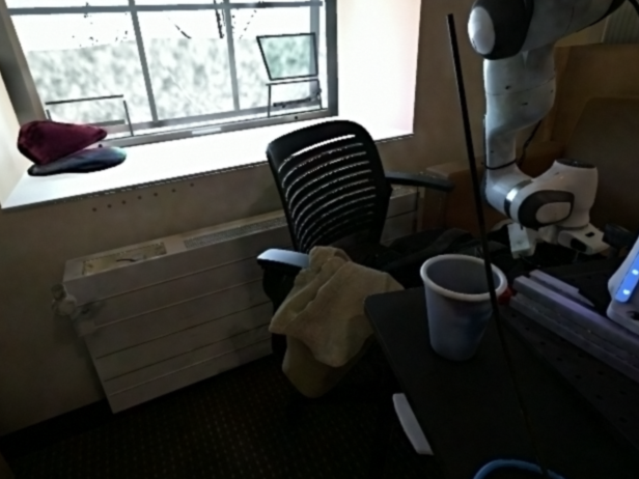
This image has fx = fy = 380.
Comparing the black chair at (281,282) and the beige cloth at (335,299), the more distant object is the black chair.
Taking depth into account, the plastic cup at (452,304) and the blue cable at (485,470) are 14.5 centimeters apart.
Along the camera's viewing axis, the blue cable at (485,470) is 33.9 centimeters out.
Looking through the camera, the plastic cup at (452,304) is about 40.9 centimeters away.
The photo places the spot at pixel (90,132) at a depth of 108.9 centimeters.
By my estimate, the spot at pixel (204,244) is 101.5 centimeters from the camera.
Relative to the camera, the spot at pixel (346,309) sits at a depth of 63.6 centimeters.
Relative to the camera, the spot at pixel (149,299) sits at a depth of 99.2 centimeters.
